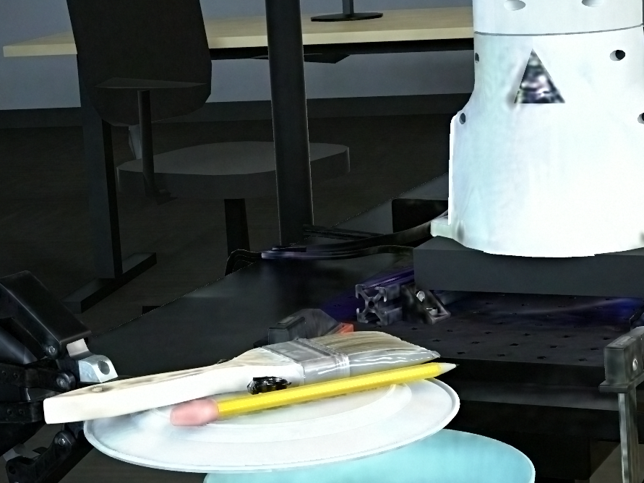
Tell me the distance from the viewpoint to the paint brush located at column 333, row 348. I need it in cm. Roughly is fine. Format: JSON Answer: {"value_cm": 93}
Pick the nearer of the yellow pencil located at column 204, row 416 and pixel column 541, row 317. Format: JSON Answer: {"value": "yellow pencil located at column 204, row 416"}
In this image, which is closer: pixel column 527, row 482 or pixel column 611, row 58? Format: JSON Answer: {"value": "pixel column 527, row 482"}
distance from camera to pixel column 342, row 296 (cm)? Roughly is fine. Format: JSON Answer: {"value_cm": 125}
